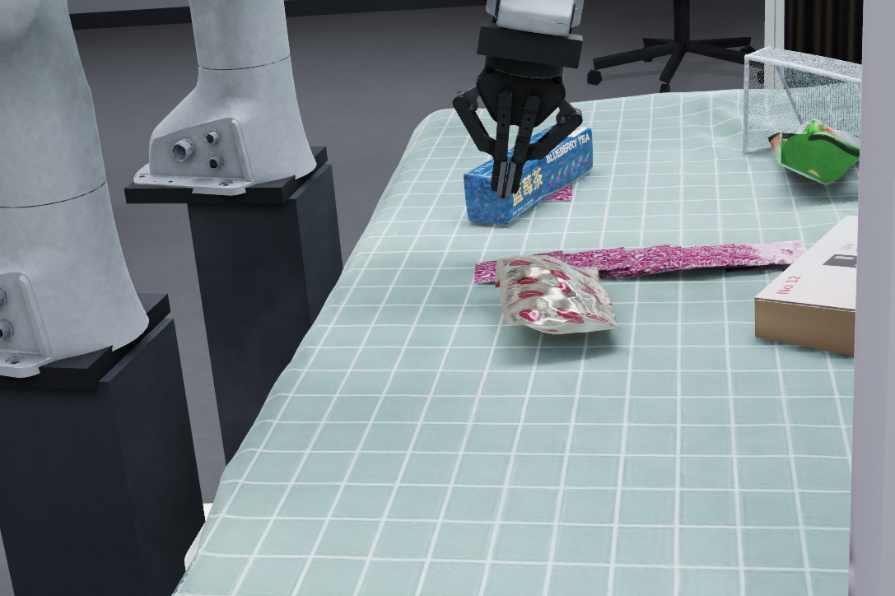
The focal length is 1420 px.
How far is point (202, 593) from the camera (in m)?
0.892
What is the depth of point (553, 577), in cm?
87.1
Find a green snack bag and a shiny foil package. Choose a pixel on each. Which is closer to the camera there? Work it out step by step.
Green snack bag: at (819, 145), depth ≈ 145.0 cm
Shiny foil package: at (538, 300), depth ≈ 119.0 cm
Compare the depths: 119.0 < 145.0
Closer: shiny foil package
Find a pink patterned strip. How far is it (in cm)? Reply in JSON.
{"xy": [652, 265], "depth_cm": 132.3}
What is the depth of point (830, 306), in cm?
111.9
